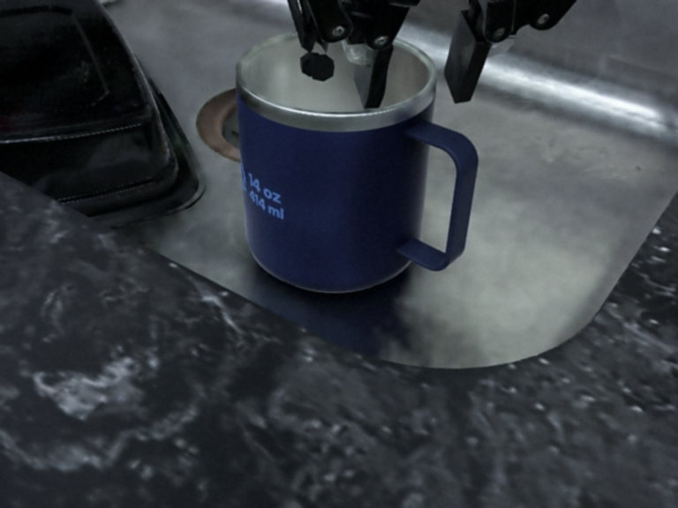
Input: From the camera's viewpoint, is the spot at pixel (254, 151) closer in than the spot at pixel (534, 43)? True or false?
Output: True
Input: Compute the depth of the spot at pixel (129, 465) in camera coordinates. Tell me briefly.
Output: Looks like 14 cm.
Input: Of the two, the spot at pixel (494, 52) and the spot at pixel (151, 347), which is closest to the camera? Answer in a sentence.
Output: The spot at pixel (151, 347) is the nearer one.
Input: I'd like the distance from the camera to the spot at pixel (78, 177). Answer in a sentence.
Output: I'd estimate 42 cm.
